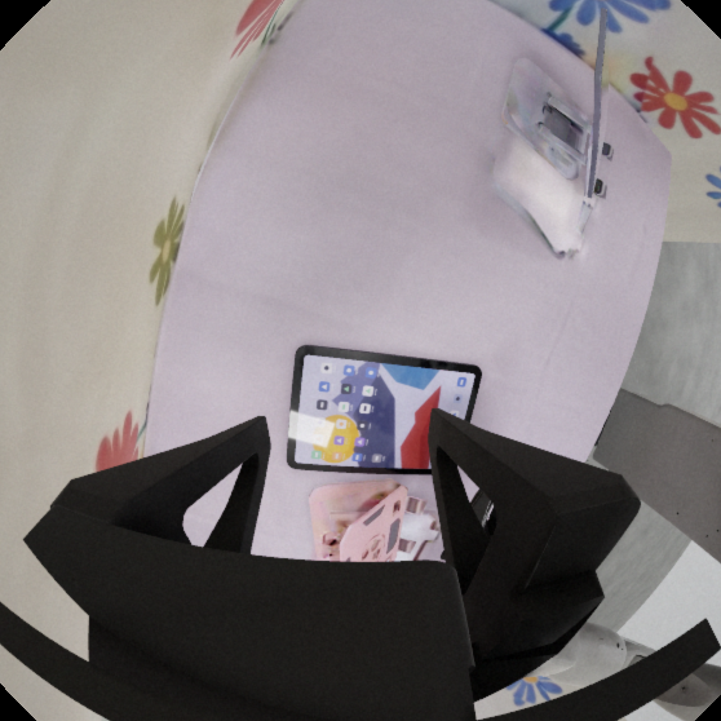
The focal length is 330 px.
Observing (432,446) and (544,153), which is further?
(544,153)

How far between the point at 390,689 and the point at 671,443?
664mm

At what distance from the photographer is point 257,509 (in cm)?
10.1

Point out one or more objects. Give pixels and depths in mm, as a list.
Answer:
- pink tablet stand [349, 520]: 368 mm
- small tablet [380, 390]: 340 mm
- white tablet stand [531, 109]: 284 mm

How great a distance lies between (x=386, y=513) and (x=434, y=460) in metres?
0.271

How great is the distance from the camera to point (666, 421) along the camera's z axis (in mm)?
411

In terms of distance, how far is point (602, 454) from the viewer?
1.789ft

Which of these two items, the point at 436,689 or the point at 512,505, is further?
the point at 512,505

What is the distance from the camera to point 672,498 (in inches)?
13.97

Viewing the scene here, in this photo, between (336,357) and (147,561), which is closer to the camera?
(147,561)

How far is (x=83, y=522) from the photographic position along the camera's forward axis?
0.036m

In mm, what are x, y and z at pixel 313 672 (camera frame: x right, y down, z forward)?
(-5, 32, 23)

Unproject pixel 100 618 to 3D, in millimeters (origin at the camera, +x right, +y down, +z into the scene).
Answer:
(-36, 35, 26)

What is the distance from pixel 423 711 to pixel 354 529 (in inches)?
11.82

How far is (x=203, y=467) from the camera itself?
0.068 m

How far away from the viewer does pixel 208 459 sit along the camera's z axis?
7.1cm

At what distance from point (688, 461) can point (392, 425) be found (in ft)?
1.718

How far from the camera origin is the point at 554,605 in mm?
40
